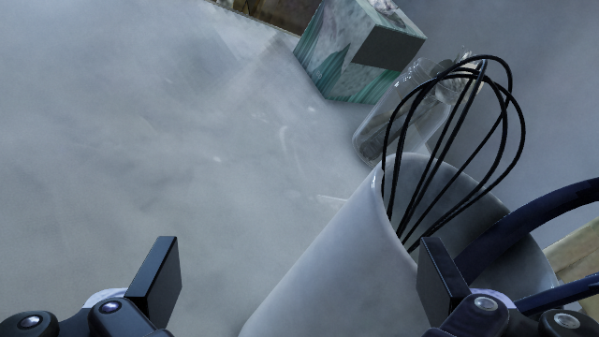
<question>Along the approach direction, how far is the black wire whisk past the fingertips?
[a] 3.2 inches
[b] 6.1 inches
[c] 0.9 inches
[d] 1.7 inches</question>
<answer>[d]</answer>
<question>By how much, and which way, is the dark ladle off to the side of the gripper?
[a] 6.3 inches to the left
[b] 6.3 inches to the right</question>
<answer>[b]</answer>
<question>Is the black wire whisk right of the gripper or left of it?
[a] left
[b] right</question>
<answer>[b]</answer>
